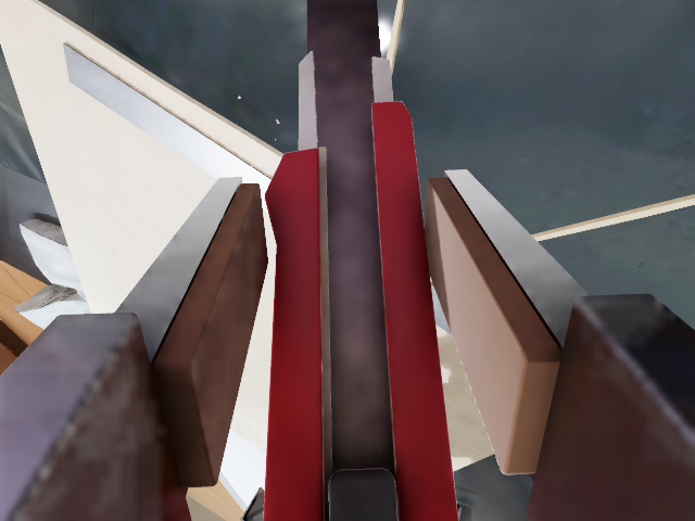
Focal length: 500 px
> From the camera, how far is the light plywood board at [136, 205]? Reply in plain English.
Looking through the camera, the light plywood board at [136, 205] is about 14.2 inches away.
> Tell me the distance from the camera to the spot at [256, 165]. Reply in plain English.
The spot at [256, 165] lies at roughly 10.6 inches from the camera.
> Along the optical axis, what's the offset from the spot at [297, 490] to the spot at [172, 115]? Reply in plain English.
The difference in camera distance, the spot at [172, 115] minus the spot at [297, 490], is 8.0 inches.
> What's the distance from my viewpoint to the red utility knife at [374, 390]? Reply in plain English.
The estimated depth of the red utility knife at [374, 390] from the camera is 3.1 inches.
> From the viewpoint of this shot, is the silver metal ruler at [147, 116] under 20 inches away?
Yes.
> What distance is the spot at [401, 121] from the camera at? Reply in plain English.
The depth of the spot at [401, 121] is 3.7 inches.
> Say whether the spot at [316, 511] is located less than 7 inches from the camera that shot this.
Yes.
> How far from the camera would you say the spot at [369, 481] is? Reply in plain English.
Judging by eye, the spot at [369, 481] is 2.6 inches from the camera.
